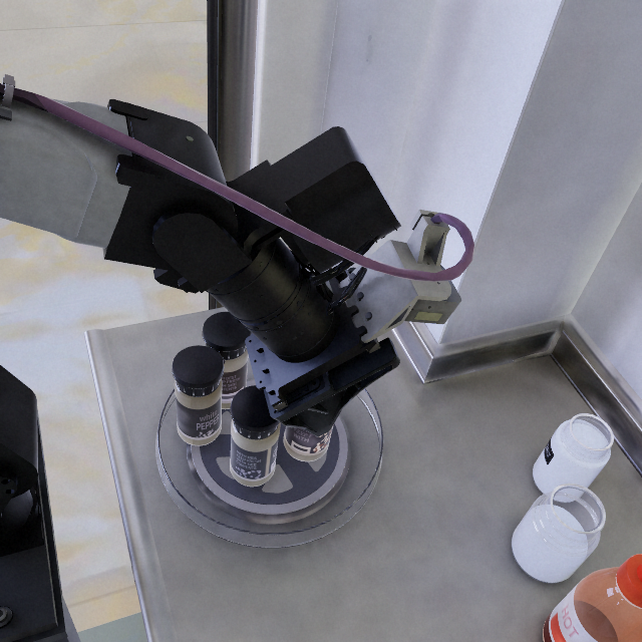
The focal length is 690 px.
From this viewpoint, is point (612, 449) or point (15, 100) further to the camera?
point (612, 449)

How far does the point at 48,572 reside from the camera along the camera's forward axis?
0.541 metres

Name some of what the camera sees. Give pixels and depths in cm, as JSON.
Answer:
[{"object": "black capped spice jar", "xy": [245, 457], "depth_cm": 57.8}]

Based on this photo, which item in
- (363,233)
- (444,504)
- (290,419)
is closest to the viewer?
(363,233)

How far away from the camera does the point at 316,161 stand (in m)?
0.395

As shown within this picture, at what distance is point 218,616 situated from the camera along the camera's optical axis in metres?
0.551

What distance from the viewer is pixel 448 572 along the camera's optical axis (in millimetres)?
598

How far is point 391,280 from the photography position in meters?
0.475

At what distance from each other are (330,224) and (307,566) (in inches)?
12.72

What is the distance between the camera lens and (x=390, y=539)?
0.613 metres

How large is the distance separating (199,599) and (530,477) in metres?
0.332

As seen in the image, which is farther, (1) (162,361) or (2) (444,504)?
(1) (162,361)

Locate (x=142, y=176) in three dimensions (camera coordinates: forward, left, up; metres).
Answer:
(0.334, 0.086, 0.070)

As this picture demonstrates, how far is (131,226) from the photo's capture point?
0.354m

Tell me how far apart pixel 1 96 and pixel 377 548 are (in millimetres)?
461

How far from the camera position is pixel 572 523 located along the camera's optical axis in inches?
23.93

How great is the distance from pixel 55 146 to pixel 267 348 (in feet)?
0.752

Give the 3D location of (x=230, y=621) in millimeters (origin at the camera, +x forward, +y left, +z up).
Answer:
(549, 72, -239)
